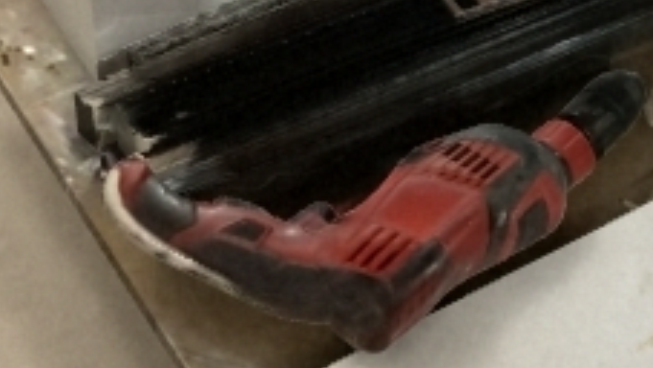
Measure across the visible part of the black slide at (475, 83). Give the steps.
Physical size ~ 4.0 cm
Edge pixels: (465, 58), (487, 111)
Apparent size = sqrt((487 - 465)**2 + (111 - 58)**2) = 57 px
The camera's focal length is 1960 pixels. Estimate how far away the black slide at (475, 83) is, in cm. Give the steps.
Depth = focal length * physical size / apparent size = 1960 * 4.0 / 57 = 137.5 cm
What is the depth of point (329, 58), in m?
1.28
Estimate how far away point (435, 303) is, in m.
1.19
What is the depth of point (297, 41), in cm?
128.9
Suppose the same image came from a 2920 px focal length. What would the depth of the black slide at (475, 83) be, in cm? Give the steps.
Depth = focal length * physical size / apparent size = 2920 * 4.0 / 57 = 204.9 cm
